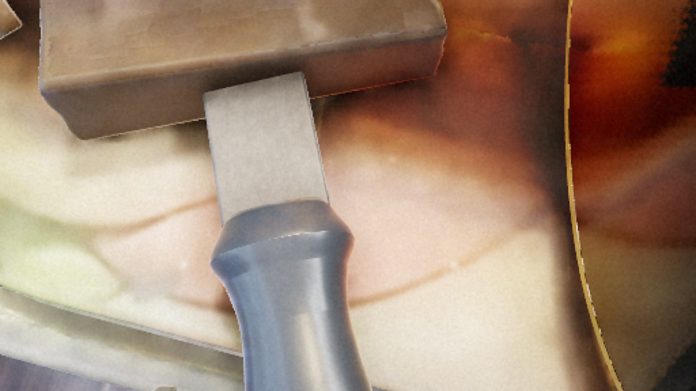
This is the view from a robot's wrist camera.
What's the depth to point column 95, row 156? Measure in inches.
5.9 inches
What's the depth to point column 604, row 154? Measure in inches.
4.7 inches
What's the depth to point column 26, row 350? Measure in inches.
5.8 inches
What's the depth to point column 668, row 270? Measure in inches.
3.9 inches
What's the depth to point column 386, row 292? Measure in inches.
5.6 inches
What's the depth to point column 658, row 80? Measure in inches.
3.9 inches
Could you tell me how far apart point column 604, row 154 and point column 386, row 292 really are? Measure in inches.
2.1 inches
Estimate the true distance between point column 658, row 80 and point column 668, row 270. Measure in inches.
1.1 inches
